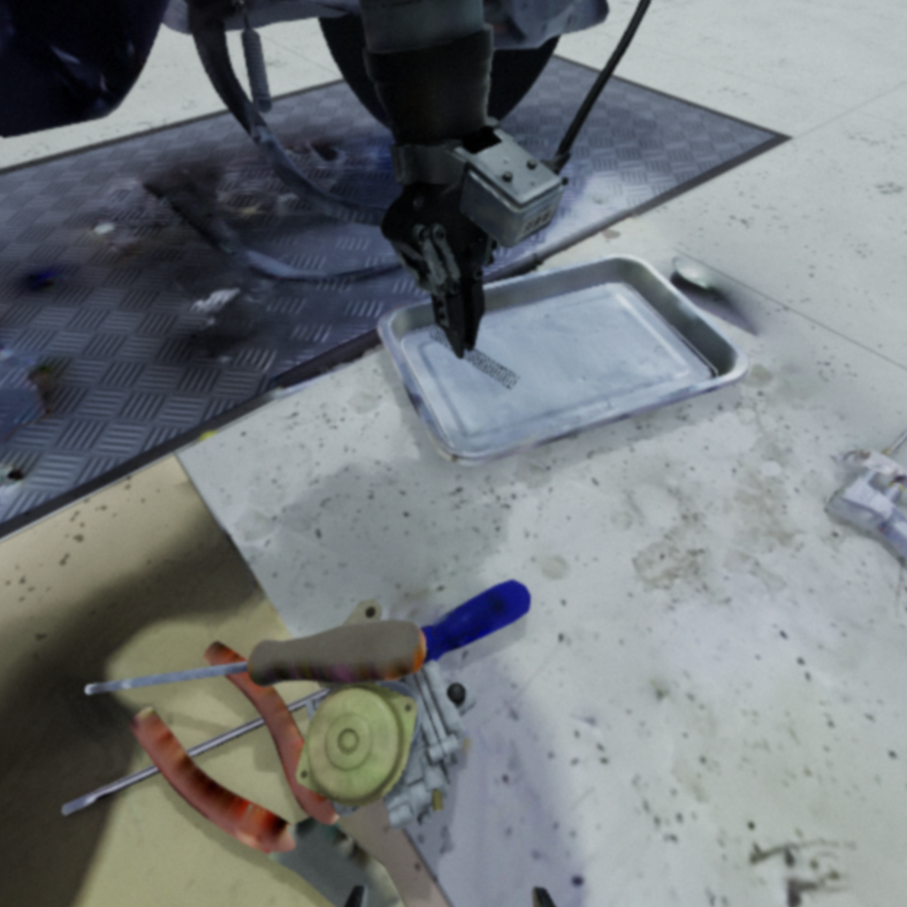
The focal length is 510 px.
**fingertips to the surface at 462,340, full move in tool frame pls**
right 0.5 in; up 6.7 in; forward 11.3 in

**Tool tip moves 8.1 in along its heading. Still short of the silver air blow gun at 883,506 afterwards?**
yes

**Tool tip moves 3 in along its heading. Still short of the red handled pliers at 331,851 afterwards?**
yes

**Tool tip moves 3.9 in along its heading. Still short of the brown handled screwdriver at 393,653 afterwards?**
yes

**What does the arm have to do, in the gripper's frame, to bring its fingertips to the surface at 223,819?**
left 4.6 in; down 4.1 in; forward 5.8 in

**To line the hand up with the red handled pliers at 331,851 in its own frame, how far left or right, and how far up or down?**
left 2.3 in; down 4.6 in

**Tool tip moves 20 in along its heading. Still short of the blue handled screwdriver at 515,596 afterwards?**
no

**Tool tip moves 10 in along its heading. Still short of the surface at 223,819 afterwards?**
no

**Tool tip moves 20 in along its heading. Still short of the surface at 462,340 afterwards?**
no

